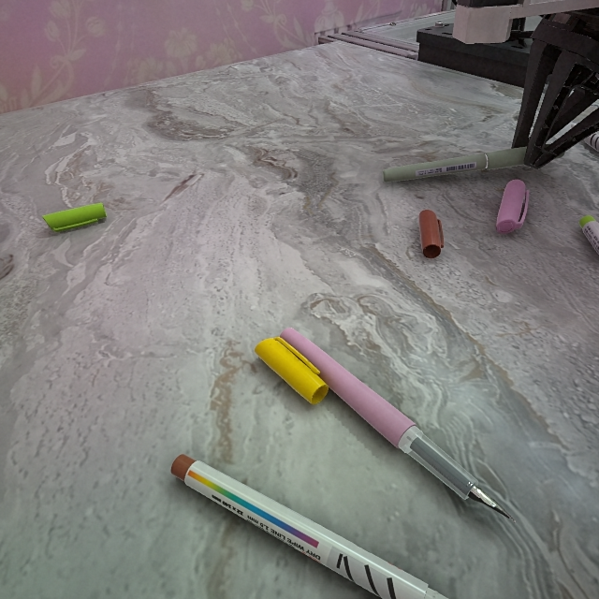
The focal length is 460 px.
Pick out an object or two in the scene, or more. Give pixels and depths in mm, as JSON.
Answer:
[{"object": "yellow pen cap", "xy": [278, 353], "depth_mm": 215}, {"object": "white pen", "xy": [345, 565], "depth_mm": 148}, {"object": "pink pen cap", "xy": [511, 218], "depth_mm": 292}, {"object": "reddish-brown pen cap", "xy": [435, 230], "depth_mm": 288}, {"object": "pale green pen cap", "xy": [516, 155], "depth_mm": 352}, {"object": "bright green pen cap", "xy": [81, 216], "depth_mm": 334}]

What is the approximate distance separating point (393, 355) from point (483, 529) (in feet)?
0.282

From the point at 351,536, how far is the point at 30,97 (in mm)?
687

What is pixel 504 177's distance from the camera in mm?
362

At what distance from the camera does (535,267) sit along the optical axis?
10.79 inches

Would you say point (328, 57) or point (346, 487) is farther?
point (328, 57)

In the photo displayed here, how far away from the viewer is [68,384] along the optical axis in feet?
0.734

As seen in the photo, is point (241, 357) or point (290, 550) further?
point (241, 357)

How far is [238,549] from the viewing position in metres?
0.162

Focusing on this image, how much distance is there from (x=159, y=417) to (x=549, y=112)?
1.085 feet

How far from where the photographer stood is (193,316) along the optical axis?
257 mm

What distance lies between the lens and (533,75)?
337mm

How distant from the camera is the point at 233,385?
218 millimetres

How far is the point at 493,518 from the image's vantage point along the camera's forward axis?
0.166m

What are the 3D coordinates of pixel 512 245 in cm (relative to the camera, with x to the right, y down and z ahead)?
(13.6, -3.4, 29.2)

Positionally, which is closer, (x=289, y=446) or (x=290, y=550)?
(x=290, y=550)

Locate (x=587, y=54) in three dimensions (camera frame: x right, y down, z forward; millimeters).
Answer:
(181, -154, 288)

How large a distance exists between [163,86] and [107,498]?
56.6cm
